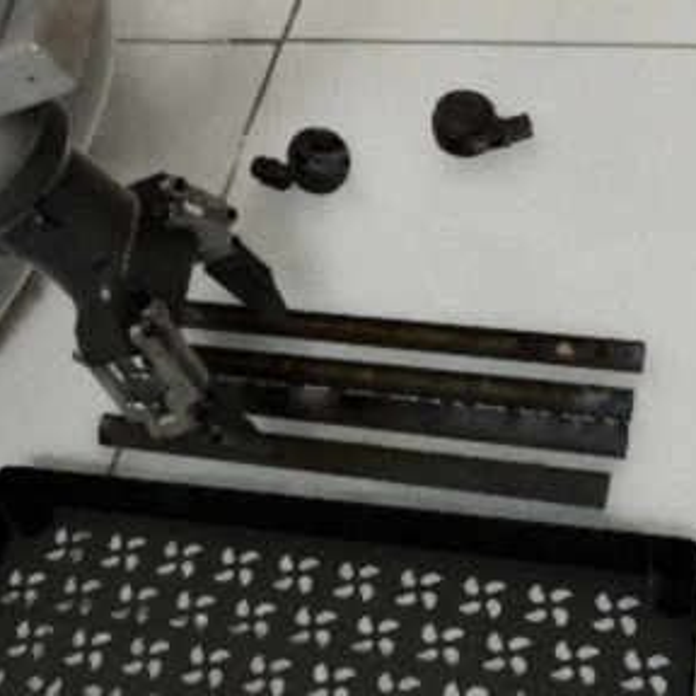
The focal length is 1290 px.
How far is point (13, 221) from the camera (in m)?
0.48
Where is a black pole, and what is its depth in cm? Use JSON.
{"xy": [225, 317], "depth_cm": 75.1}
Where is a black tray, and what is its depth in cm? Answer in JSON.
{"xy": [332, 528], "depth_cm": 65.3}
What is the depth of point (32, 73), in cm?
42.1
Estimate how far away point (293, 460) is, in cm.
68.1
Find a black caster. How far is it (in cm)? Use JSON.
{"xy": [479, 134], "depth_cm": 80.0}
